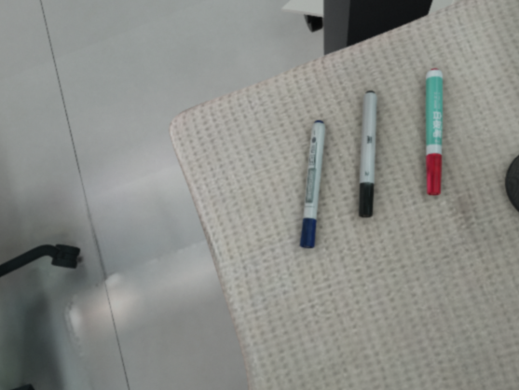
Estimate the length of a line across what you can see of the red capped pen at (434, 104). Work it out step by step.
Physical size: about 9.8 cm
Edges: (434, 68), (434, 153)
Apparent size = 153 - 68 = 85 px
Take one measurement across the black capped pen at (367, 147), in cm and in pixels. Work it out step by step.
Physical size: about 10.5 cm
Edges: (366, 181), (370, 90)
Apparent size = sqrt((370 - 366)^2 + (181 - 90)^2) = 91 px
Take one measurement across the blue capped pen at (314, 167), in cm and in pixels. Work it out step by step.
Physical size: about 11.1 cm
Edges: (309, 218), (319, 120)
Apparent size = sqrt((319 - 309)^2 + (218 - 120)^2) = 99 px
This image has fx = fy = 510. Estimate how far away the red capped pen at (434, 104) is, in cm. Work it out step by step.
Distance from the camera = focal length * physical size / apparent size = 510 * 9.8 / 85 = 58.8 cm
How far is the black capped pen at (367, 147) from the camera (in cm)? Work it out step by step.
Distance from the camera = focal length * physical size / apparent size = 510 * 10.5 / 91 = 58.8 cm
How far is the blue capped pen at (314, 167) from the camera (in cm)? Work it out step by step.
Distance from the camera = focal length * physical size / apparent size = 510 * 11.1 / 99 = 57.2 cm
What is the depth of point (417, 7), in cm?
81.9
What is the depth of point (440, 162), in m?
0.538
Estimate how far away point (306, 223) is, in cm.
54.0
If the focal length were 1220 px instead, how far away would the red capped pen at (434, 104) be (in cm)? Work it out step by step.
Distance from the camera = focal length * physical size / apparent size = 1220 * 9.8 / 85 = 140.7 cm
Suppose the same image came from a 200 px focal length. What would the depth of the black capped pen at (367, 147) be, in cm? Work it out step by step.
Distance from the camera = focal length * physical size / apparent size = 200 * 10.5 / 91 = 23.1 cm
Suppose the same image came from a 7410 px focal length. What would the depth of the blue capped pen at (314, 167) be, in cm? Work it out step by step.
Distance from the camera = focal length * physical size / apparent size = 7410 * 11.1 / 99 = 830.8 cm
